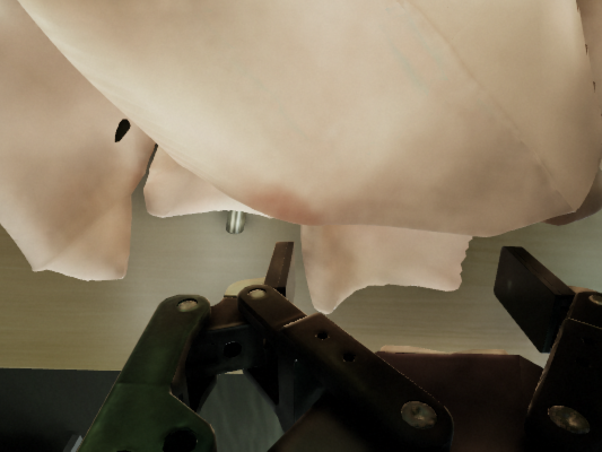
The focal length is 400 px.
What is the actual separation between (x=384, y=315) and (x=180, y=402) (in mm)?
164

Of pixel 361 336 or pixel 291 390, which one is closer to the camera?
pixel 291 390

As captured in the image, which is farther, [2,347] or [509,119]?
[2,347]

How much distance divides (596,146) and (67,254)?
17.8 centimetres

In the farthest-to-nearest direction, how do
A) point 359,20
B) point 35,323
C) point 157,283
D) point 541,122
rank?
point 35,323, point 157,283, point 541,122, point 359,20

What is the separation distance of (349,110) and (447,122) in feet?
0.073

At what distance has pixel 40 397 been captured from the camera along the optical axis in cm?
144.6

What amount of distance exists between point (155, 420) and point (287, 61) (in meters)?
0.066

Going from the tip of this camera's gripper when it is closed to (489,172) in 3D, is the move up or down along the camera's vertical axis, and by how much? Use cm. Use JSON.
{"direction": "up", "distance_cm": 2.4}

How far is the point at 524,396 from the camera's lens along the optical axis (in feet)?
0.263

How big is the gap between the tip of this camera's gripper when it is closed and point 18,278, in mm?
206

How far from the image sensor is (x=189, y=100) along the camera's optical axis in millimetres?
68

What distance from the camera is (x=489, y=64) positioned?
77mm

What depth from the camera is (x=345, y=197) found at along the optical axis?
0.285 feet

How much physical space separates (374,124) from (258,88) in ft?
0.080

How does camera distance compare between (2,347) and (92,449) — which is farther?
(2,347)

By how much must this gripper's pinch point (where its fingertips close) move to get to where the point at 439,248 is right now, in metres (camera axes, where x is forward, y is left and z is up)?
(0.004, -0.022, 0.003)

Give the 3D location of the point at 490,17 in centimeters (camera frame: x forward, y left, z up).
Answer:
(7.8, -3.7, 4.1)

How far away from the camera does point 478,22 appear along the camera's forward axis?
7.5 centimetres

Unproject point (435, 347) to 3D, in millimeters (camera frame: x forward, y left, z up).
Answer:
(234, -79, -71)

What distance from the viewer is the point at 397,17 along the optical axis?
0.065 metres

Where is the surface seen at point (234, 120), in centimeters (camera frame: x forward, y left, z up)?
(6.8, 1.1, 1.8)

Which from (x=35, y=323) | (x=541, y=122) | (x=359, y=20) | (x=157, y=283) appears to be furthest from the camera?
(x=35, y=323)

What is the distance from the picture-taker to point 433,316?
222 mm

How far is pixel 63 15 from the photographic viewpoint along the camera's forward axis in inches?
2.57

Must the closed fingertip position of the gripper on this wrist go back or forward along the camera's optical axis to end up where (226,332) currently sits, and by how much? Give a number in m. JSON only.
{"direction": "back", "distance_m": 0.060}

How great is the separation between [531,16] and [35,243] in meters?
0.167
